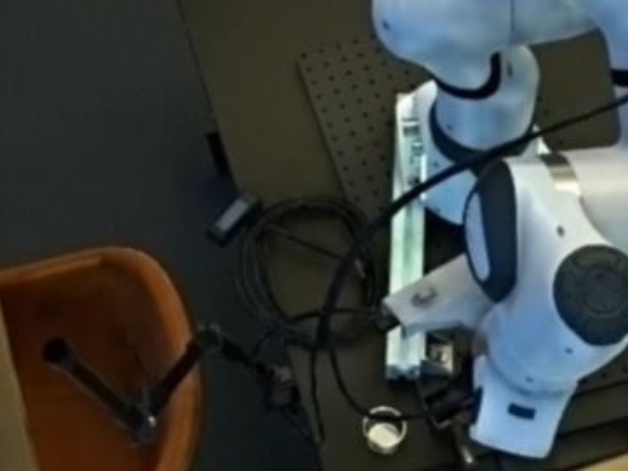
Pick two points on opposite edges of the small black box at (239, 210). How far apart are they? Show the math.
Actual size ≈ 8.7 cm
Opposite edges: (212, 241), (255, 194)
Size in pixels = sqrt((255 - 212)^2 + (241 - 194)^2) = 64 px
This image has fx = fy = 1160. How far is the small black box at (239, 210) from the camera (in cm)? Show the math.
Distance = focal length * actual size / size in pixels = 1160 * 8.7 / 64 = 157.7 cm
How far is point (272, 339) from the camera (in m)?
2.339
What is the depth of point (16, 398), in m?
1.497
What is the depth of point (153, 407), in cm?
115.1
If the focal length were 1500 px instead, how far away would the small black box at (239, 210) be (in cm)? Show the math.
Distance = focal length * actual size / size in pixels = 1500 * 8.7 / 64 = 203.9 cm
